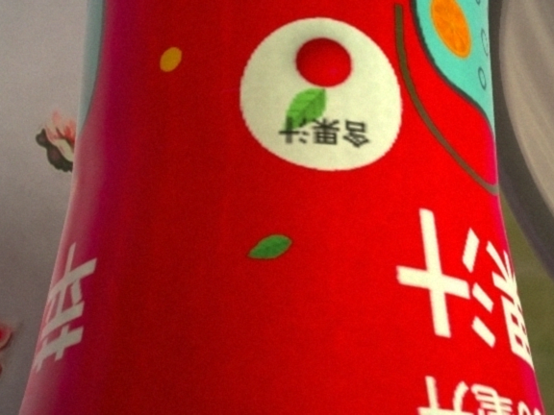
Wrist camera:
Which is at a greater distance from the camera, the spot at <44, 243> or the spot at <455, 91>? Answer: The spot at <44, 243>
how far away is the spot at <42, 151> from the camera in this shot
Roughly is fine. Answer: 56 cm
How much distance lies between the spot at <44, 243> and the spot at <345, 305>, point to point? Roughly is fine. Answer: 53 cm
